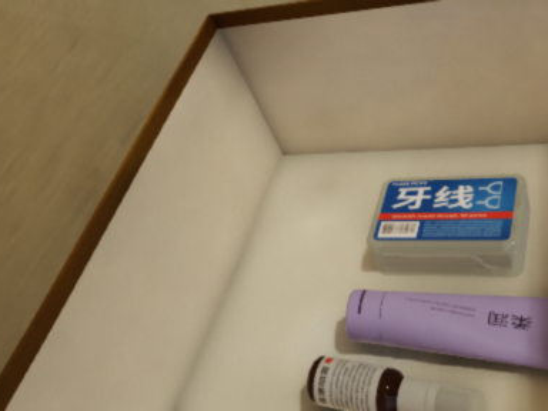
distance camera the purple cream tube at (x=455, y=327)
1. 71 cm
2. 38 cm
3. 21 cm
-> 2
distance from camera to pixel (x=437, y=117)?
1. 71 cm
2. 49 cm
-> 2
Which object has the greater depth, the floss pick case at (x=400, y=243) or pixel (x=373, y=114)?
1. the floss pick case at (x=400, y=243)
2. pixel (x=373, y=114)
-> 2
